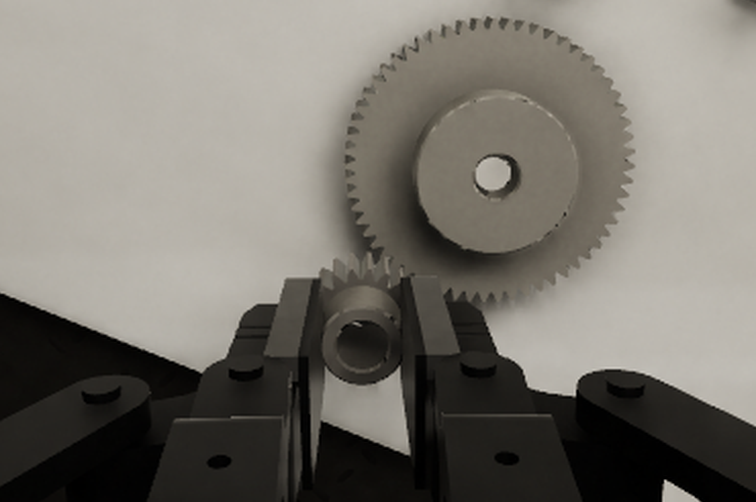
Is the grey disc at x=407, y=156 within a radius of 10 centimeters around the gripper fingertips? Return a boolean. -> true
